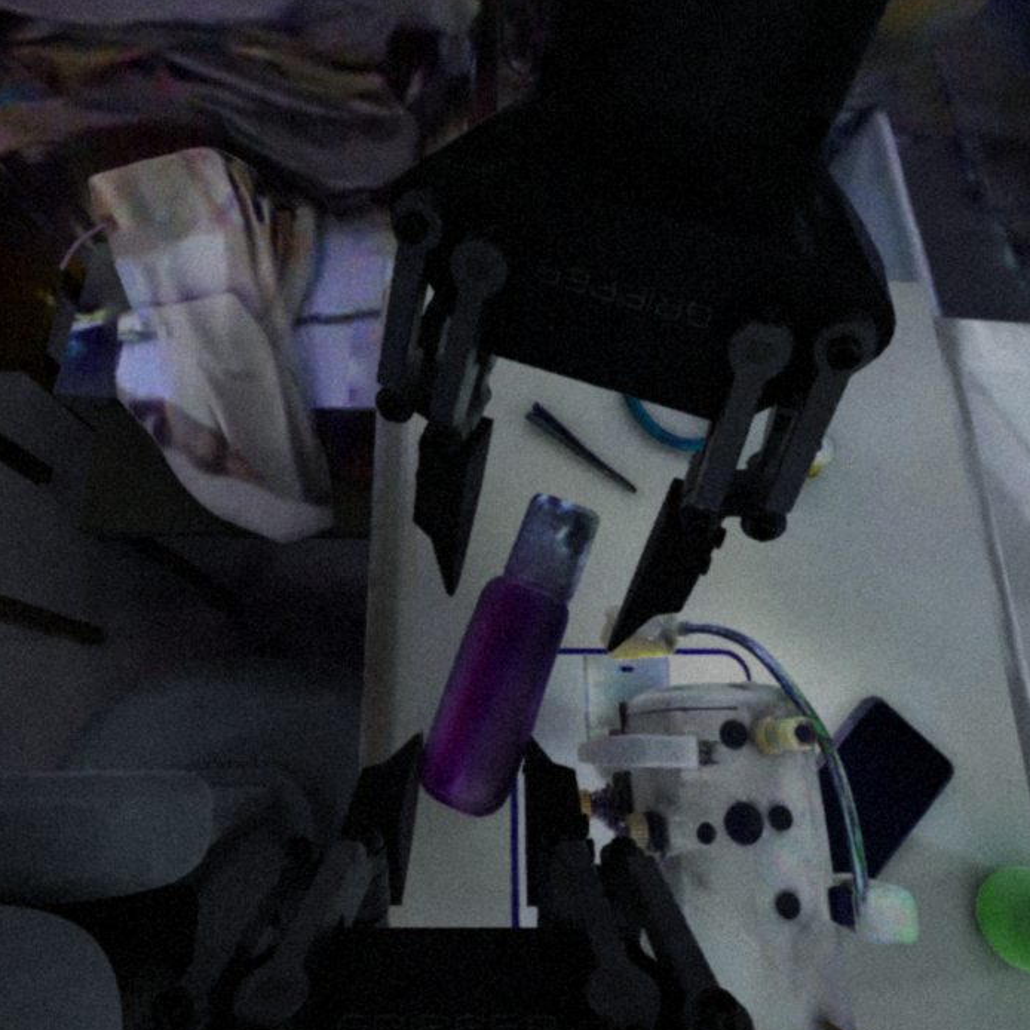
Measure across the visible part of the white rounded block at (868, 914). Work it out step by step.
Actual size ≈ 2.6 cm
Endpoints: (854, 933), (891, 884)
Size in the image = √((891 − 854)² + (933 − 884)²) = 61 px
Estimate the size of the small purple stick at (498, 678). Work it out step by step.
Actual size ≈ 9.8 cm
Endpoints: (453, 808), (562, 500)
Size in the image = √((562 − 453)² + (808 − 500)²) = 327 px
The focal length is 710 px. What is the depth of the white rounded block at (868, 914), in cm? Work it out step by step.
Distance from the camera = focal length × actual size / size in the image = 710 × 2.6 / 61 = 30.3 cm
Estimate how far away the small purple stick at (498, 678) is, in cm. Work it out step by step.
Distance from the camera = focal length × actual size / size in the image = 710 × 9.8 / 327 = 21.3 cm
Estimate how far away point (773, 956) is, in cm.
30.2
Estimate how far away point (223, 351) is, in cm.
83.9
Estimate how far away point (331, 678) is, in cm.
105.0
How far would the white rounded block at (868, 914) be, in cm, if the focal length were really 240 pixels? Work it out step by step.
Distance from the camera = focal length × actual size / size in the image = 240 × 2.6 / 61 = 10.2 cm
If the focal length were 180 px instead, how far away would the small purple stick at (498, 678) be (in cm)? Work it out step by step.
Distance from the camera = focal length × actual size / size in the image = 180 × 9.8 / 327 = 5.4 cm
